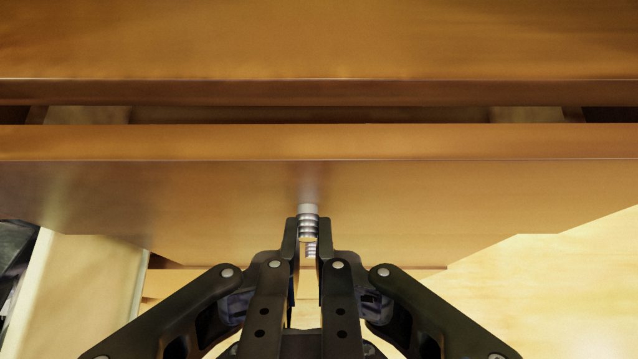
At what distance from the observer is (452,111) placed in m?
0.269

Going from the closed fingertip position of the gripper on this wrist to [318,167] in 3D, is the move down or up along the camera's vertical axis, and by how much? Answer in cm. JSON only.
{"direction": "up", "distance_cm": 3.4}

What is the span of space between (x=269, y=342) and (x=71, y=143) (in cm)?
10.8

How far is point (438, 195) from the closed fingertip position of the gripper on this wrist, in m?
0.069

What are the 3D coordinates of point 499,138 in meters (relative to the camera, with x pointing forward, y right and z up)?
(0.134, 0.071, 0.016)

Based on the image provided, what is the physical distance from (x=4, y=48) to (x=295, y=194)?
0.431 feet

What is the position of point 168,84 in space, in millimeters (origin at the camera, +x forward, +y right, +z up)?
(133, -58, 37)

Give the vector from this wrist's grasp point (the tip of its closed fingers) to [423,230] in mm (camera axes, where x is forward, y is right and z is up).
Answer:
(46, 76, -5)

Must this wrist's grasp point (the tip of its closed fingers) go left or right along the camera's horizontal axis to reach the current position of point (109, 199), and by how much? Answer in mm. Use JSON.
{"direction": "left", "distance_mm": 99}

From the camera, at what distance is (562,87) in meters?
0.134

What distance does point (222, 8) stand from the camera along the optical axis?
0.144 metres

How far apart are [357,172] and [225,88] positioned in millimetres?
63

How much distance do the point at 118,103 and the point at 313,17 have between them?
90 millimetres

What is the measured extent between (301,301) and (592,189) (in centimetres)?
106.2

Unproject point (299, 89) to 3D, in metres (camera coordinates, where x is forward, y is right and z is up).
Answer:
(0.135, -0.008, 0.036)

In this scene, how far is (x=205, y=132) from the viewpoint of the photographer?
0.444 ft

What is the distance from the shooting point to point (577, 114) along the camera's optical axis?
0.185 meters

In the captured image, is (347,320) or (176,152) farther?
(176,152)

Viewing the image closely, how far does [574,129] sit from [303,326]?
1.092 meters

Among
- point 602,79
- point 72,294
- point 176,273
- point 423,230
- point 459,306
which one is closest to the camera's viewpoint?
point 602,79

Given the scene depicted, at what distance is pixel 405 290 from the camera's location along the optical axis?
0.406 feet

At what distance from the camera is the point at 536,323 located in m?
1.101

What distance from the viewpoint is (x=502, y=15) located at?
142 millimetres

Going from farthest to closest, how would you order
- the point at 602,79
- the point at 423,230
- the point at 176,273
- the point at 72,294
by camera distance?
the point at 176,273
the point at 72,294
the point at 423,230
the point at 602,79

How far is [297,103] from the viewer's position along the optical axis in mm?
144

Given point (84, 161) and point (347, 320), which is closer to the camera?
point (347, 320)

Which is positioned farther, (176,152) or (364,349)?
(176,152)
